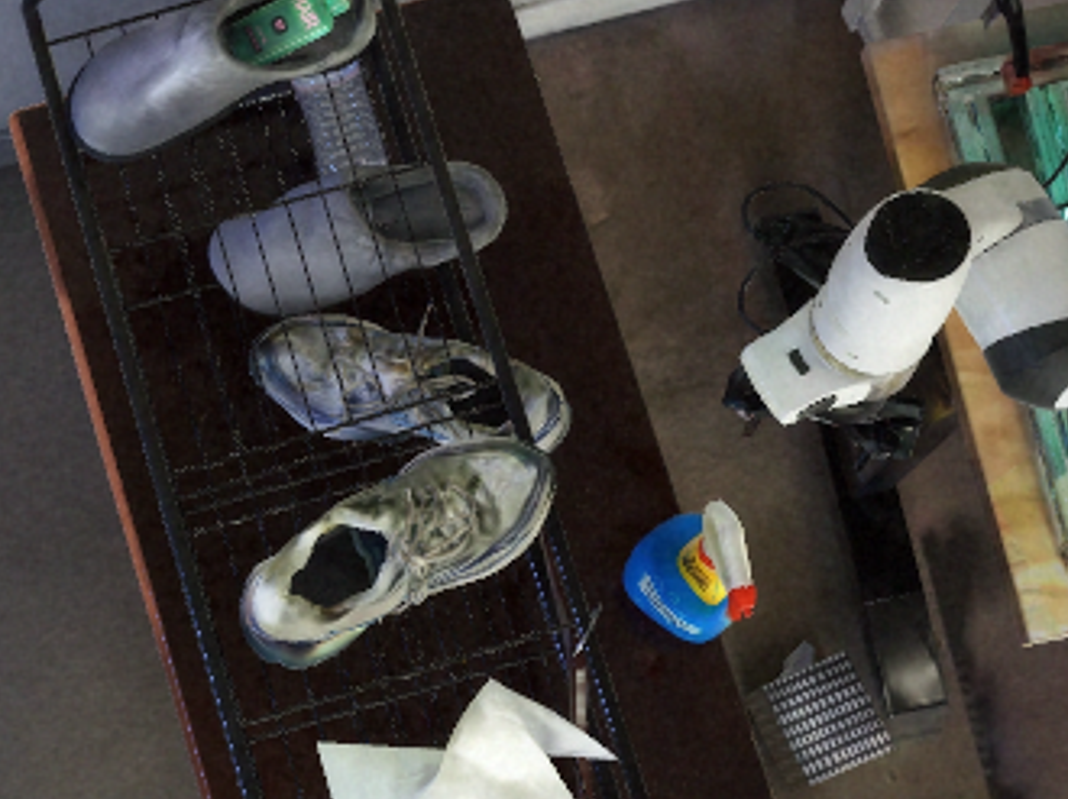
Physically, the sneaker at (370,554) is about 0.27 m in length.
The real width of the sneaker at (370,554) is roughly 0.09 m.
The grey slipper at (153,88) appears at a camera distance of 1.95 m.
